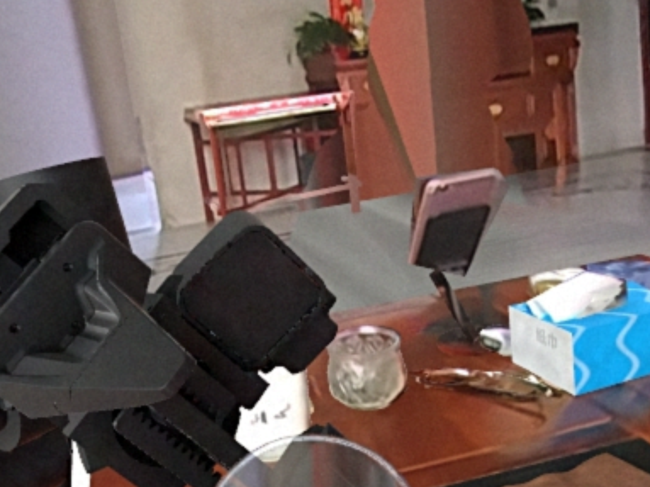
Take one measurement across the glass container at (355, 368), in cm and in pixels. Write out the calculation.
Physical span ≈ 7.4 cm
Edge pixels: (327, 370), (405, 366)
Span in pixels = sqrt((405 - 327)^2 + (370 - 366)^2) = 78 px
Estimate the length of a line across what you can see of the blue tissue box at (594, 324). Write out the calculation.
Physical span ≈ 11.0 cm
Edge pixels: (579, 273), (612, 384)
Span in pixels = sqrt((612 - 579)^2 + (384 - 273)^2) = 116 px
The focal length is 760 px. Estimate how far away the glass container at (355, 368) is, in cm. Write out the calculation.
Depth = focal length * physical span / span in pixels = 760 * 7.4 / 78 = 72.1 cm
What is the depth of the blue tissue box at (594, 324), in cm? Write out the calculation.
Depth = focal length * physical span / span in pixels = 760 * 11.0 / 116 = 72.1 cm
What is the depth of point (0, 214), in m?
0.238
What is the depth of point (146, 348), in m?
0.199
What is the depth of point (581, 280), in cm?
74.5
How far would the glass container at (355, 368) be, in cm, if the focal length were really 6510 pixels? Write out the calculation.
Depth = focal length * physical span / span in pixels = 6510 * 7.4 / 78 = 617.6 cm
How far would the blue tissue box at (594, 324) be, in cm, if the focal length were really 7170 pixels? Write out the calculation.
Depth = focal length * physical span / span in pixels = 7170 * 11.0 / 116 = 679.9 cm
